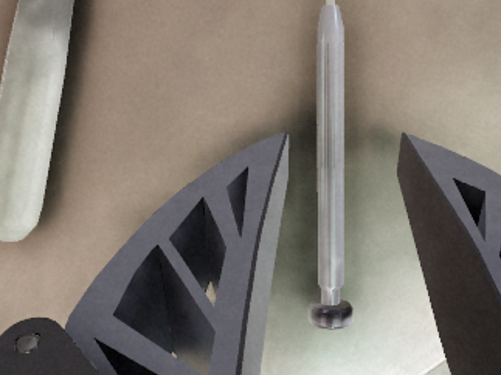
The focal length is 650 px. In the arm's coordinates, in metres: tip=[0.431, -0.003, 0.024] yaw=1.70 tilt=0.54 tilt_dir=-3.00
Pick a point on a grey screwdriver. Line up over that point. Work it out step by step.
Grey screwdriver: pixel (2, 197)
Going straight down, the gripper lands at: (335, 169)
Offset right in the picture ≈ -0.074 m
Offset up in the picture ≈ -0.005 m
Picture right, in the arm's axes = (cos(yaw), sin(yaw)) = (cos(1.70), sin(1.70)) = (-0.129, 0.992)
Picture up, in the arm's axes = (-sin(yaw), cos(yaw)) = (-0.992, -0.129)
Move = offset right * picture right + offset up * picture up = -0.074 * (-0.129, 0.992) + (-0.005) * (-0.992, -0.129) = (0.015, -0.073) m
New position = tip + move = (0.431, -0.003) + (0.015, -0.073) = (0.446, -0.076) m
Length of the move = sqrt(0.015^2 + (-0.073)^2) = 0.075 m
Lined up already (within 0.02 m)? 0.075 >= 0.02, so no
